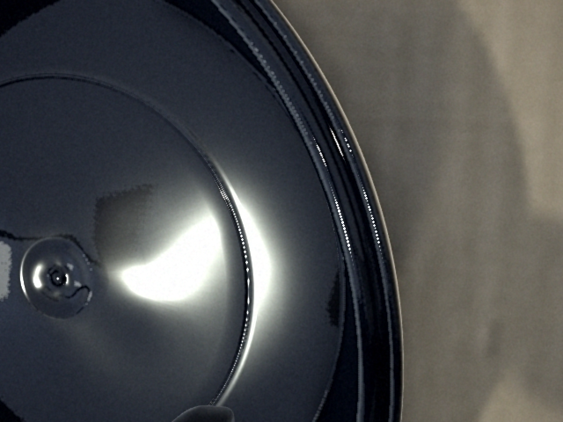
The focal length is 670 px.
Q1. How far back from the lens is the spot at pixel x=311, y=184? Measure in centimeters. Just the number.
A1. 12.0

Q2. what is distance of the spot at pixel x=256, y=165 to the camera
Measure in centimeters. Just the number.
A2. 12.3

Q3. How far does the spot at pixel x=138, y=64 lie from the point of view of this shot? Measure in centimeters. Just the number.
A3. 12.6

Q4. Tell me: the spot at pixel x=371, y=301 or the spot at pixel x=202, y=147, which is nearer the camera?
A4. spot at pixel x=371, y=301

Q5. I want to know how far the spot at pixel x=411, y=387 is from the camera. Measure in centimeters. Just the number.
A5. 12.3

Q6. How far away from the viewer does the spot at pixel x=237, y=250 sit? Measure in centimeters. Just the number.
A6. 12.6

